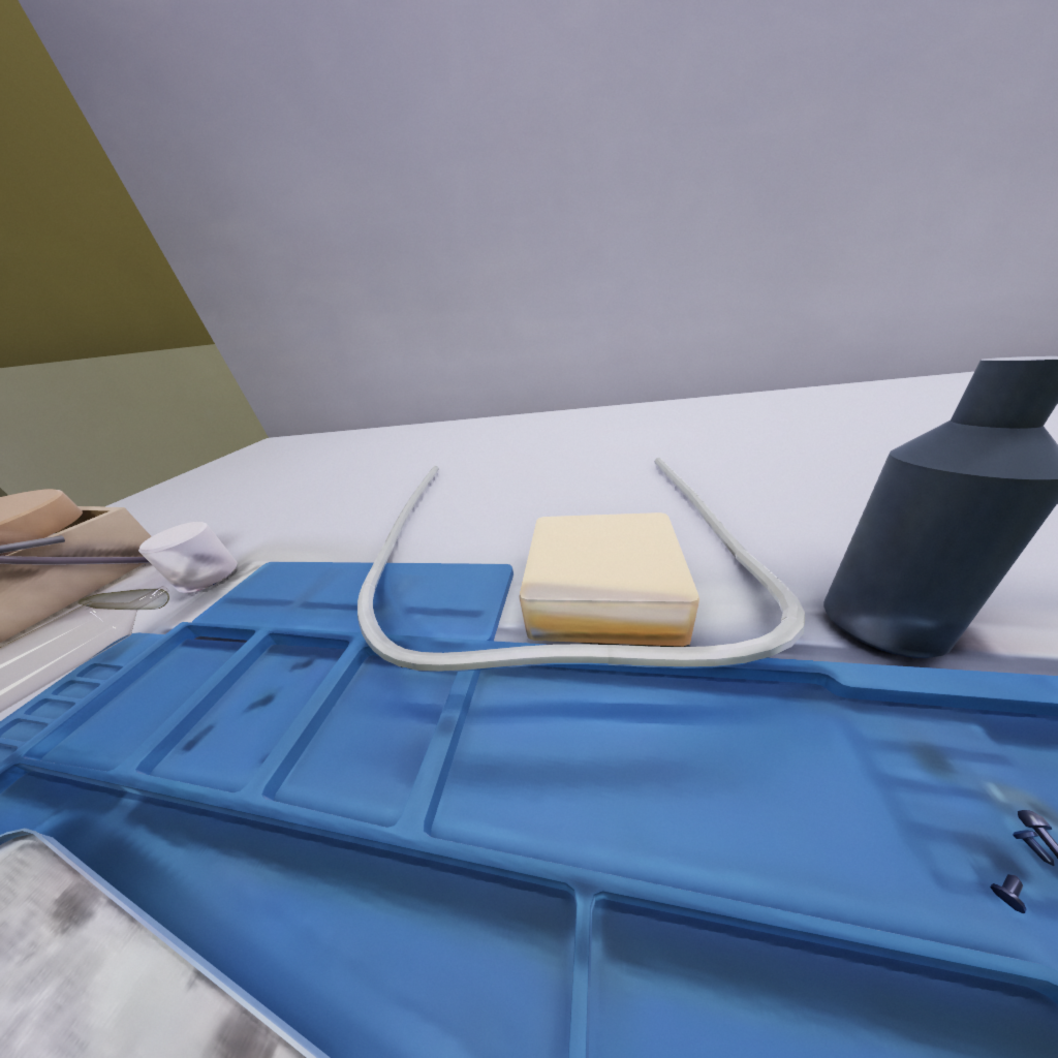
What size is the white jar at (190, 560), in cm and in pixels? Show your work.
Physical size ≈ 3.2 cm
Opposite edges: (166, 530), (211, 585)
Apparent size = √((211 - 166)² + (585 - 530)²) = 71 px
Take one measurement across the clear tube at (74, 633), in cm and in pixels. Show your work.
Physical size ≈ 1.8 cm
Opposite edges: (63, 614), (89, 660)
Apparent size = √((89 - 63)² + (660 - 614)²) = 53 px
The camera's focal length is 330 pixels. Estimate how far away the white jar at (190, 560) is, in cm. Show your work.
Depth = focal length × physical size / apparent size = 330 × 3.2 / 71 = 14.9 cm
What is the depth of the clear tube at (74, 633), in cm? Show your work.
Depth = focal length × physical size / apparent size = 330 × 1.8 / 53 = 11.2 cm
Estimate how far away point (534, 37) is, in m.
0.210
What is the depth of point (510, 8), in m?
0.206
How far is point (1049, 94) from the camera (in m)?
0.194
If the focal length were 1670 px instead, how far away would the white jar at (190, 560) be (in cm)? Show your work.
Depth = focal length × physical size / apparent size = 1670 × 3.2 / 71 = 75.3 cm
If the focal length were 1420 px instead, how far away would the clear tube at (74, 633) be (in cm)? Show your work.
Depth = focal length × physical size / apparent size = 1420 × 1.8 / 53 = 48.2 cm
